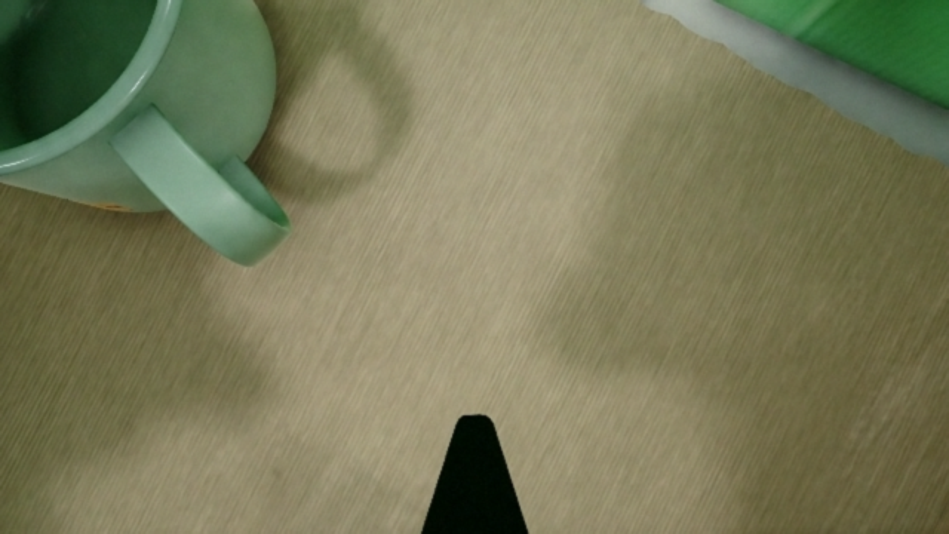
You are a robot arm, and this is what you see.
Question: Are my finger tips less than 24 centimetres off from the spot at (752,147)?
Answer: Yep

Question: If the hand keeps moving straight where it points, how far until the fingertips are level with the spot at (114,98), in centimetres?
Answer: 6.2

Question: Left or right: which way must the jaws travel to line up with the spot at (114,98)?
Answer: left

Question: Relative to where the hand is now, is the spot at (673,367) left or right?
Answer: right

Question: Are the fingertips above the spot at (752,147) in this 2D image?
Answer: Nope

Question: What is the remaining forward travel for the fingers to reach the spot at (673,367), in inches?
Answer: 2.9

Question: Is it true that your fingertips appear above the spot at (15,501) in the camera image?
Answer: Yep

